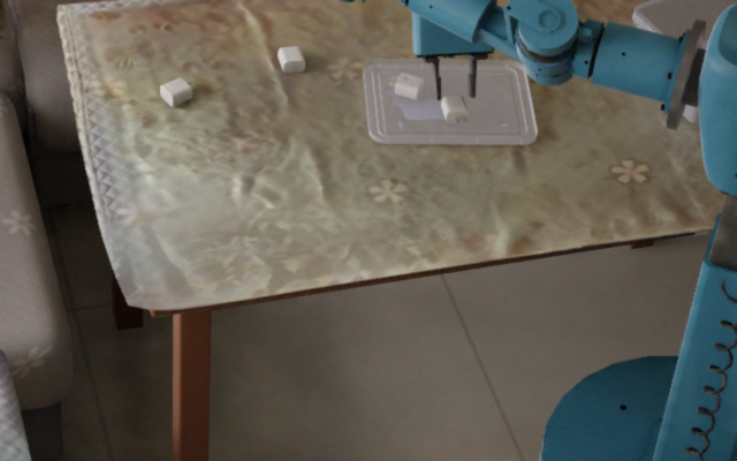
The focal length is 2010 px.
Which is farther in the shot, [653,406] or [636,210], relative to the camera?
[653,406]

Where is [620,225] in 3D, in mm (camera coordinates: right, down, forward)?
(433, -9, 3464)

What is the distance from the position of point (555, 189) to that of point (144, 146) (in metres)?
0.724

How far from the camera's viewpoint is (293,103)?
11.951ft

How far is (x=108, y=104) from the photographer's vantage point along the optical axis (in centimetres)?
360.6

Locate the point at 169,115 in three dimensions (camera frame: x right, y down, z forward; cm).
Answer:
(-35.5, -20.5, 359.4)

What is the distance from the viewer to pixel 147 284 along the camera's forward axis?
10.777 ft

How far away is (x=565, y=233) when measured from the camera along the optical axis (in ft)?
11.287

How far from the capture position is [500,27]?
10.649 feet

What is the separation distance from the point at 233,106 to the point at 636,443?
96.8cm

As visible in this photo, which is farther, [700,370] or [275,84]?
[275,84]

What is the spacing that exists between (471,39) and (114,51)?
0.787m

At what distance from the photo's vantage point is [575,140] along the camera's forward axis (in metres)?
3.621

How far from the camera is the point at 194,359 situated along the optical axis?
3446 mm

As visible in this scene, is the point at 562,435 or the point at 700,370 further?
the point at 562,435

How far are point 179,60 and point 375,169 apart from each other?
0.456m

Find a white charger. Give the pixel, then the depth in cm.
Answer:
(291, 53), 370.1 cm

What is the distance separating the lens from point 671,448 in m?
3.575
